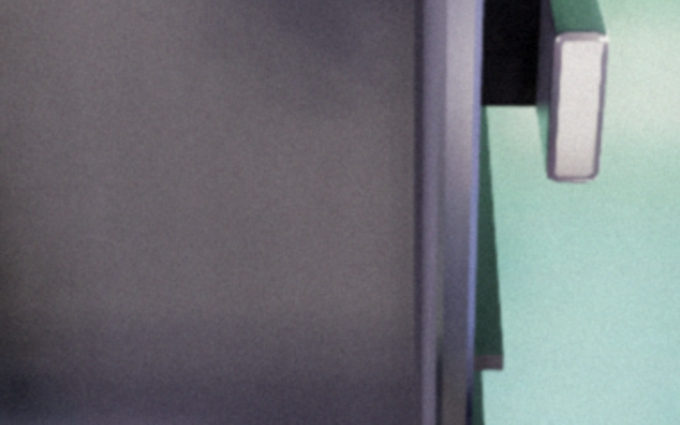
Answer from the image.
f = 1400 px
Where along the depth axis is the surface at (336, 8), counting from the camera? Round it.

Around 0.14 metres.

Could you estimate how far the surface at (36, 85) is from the camera? Round it.

Around 0.15 metres.

What's the spatial distance between the surface at (585, 242) and the surface at (209, 169)? Round it.

Around 0.04 metres.

what is distance between the surface at (634, 350) and the surface at (36, 85)
Round it.

Around 0.08 metres.

Compute the norm of the vector from the surface at (336, 8) to the surface at (47, 47). Round it.

Around 0.03 metres.

Depth estimate for the surface at (585, 278), please. Round it.

Around 0.16 metres.

